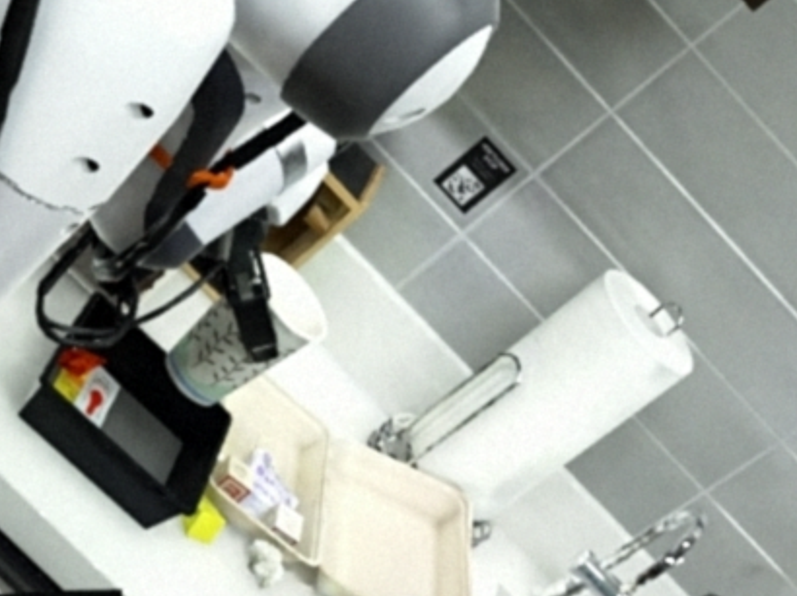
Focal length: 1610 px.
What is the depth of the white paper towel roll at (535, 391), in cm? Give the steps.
Actual span ≈ 13.3 cm
Edge pixels: (503, 353), (584, 450)
Apparent span = sqrt((584 - 503)^2 + (450 - 353)^2) = 126 px
Depth = focal length * actual span / apparent span = 1610 * 13.3 / 126 = 169.9 cm
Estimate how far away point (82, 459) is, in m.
1.334
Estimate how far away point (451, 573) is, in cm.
158.6
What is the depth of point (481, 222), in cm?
173.7
